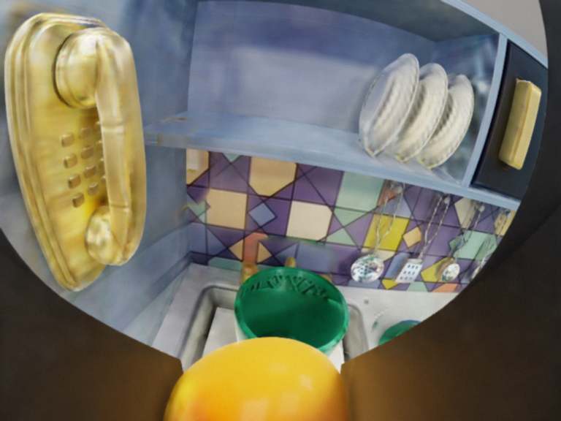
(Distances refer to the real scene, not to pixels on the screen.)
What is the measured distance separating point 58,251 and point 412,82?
227 mm

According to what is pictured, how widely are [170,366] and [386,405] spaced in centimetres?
6.5

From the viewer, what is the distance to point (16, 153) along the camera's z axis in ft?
0.208

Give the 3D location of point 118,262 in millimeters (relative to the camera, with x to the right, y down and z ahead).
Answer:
(-90, 29, 121)

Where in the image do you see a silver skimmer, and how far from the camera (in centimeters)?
(362,274), 33.0 centimeters

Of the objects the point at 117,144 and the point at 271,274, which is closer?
the point at 117,144

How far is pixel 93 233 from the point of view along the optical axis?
11.0 centimetres

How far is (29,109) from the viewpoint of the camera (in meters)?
0.060

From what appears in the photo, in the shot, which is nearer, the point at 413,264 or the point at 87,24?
the point at 87,24

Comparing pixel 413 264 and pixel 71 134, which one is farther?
pixel 413 264

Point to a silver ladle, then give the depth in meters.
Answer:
[448, 270], 0.327 meters

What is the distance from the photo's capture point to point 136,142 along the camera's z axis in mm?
99

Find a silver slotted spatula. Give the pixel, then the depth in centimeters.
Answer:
(410,273), 32.3 centimeters

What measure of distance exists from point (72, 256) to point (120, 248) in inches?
1.12

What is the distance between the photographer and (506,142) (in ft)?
0.440

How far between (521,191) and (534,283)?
24.0cm

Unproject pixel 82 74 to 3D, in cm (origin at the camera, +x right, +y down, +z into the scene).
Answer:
(-7.8, -5.3, 6.9)

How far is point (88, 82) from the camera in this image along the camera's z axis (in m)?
0.073

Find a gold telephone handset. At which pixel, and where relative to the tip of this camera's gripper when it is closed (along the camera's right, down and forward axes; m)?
(109, 232), offset (-0.082, -0.048, 0.036)

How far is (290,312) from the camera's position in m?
0.266

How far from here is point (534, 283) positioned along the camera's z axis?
15 millimetres
